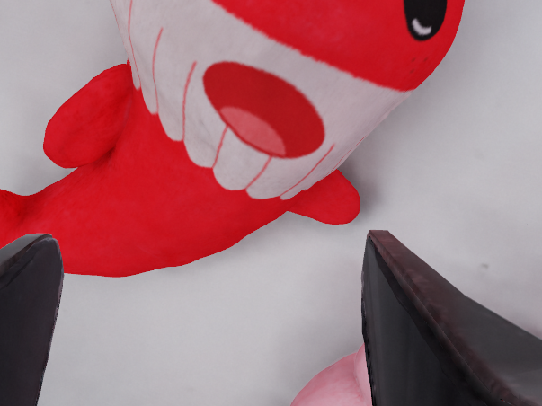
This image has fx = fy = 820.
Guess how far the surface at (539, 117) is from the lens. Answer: ~30.5 cm
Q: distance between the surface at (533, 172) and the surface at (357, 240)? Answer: ~7.3 cm
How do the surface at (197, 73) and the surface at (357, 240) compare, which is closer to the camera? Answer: the surface at (197, 73)
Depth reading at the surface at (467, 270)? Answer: ~32.5 cm
